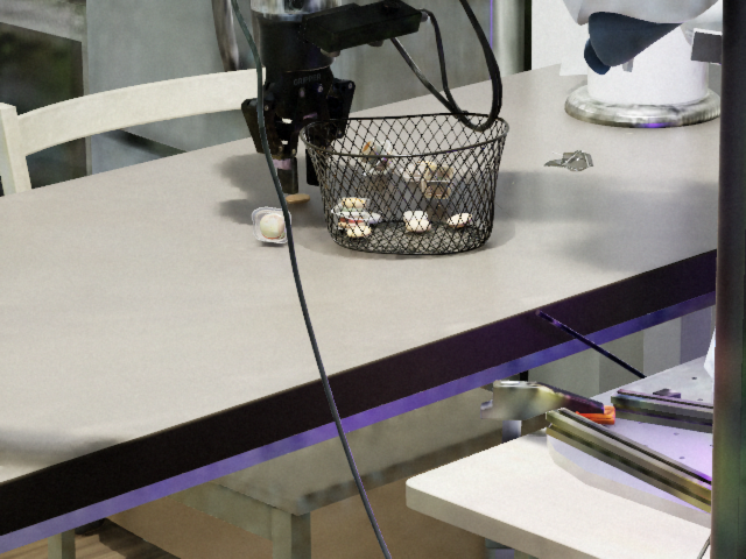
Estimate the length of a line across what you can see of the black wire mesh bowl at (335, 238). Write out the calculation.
Physical size ~ 17.3 cm
Edges: (319, 184), (496, 184)
Apparent size = 496 - 319 = 177 px
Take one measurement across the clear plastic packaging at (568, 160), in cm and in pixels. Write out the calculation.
Physical size ~ 4.3 cm
Edges: (551, 160), (591, 160)
Apparent size = 591 - 551 = 40 px
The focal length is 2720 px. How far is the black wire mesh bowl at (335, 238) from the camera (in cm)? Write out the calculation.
Distance from the camera = focal length * physical size / apparent size = 2720 * 17.3 / 177 = 265.9 cm
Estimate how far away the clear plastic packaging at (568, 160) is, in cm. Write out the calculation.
Distance from the camera = focal length * physical size / apparent size = 2720 * 4.3 / 40 = 292.4 cm
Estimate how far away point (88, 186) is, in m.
2.77
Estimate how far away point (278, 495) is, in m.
2.75
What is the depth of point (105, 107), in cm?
308.3
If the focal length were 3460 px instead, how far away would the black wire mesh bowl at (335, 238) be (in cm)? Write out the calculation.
Distance from the camera = focal length * physical size / apparent size = 3460 * 17.3 / 177 = 338.2 cm
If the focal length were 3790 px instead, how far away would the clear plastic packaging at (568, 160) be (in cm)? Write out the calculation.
Distance from the camera = focal length * physical size / apparent size = 3790 * 4.3 / 40 = 407.4 cm
